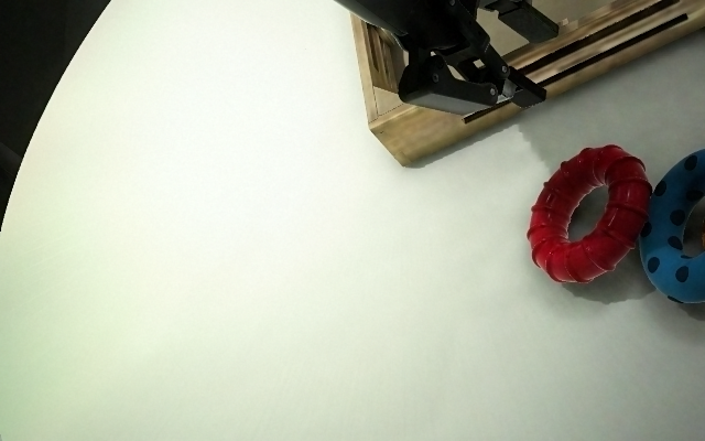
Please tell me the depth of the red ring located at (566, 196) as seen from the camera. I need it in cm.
Approx. 72.2 centimeters
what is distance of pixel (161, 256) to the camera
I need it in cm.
Approx. 94.2 centimeters
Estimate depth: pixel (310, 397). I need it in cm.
Approx. 78.2 centimeters
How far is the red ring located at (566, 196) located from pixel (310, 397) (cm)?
Approx. 23.3 centimeters
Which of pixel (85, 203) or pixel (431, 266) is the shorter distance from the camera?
Pixel (431, 266)
